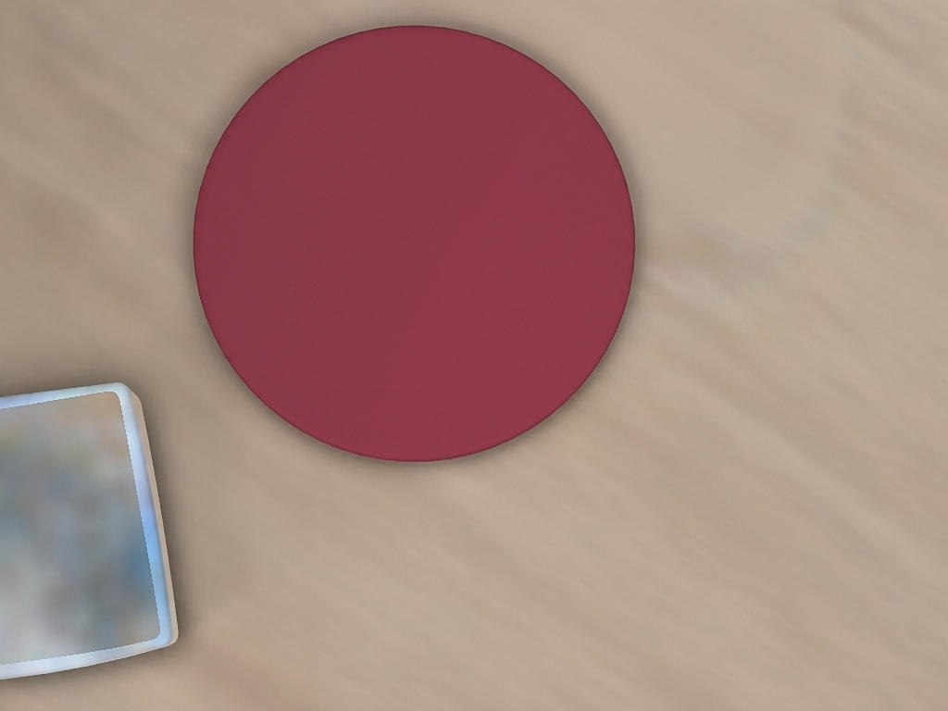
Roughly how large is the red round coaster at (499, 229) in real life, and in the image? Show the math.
Real size: about 9.0 cm
Edges: (259, 398), (569, 87)
Size in pixels = sqrt((569 - 259)^2 + (398 - 87)^2) = 439 px
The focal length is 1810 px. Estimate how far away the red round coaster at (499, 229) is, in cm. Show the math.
Depth = focal length * real size / size in pixels = 1810 * 9.0 / 439 = 37.1 cm
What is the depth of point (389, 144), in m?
0.369
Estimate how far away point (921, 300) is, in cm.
37.3
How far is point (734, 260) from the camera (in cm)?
37.3
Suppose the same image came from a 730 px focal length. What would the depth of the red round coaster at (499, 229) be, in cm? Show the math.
Depth = focal length * real size / size in pixels = 730 * 9.0 / 439 = 15.0 cm
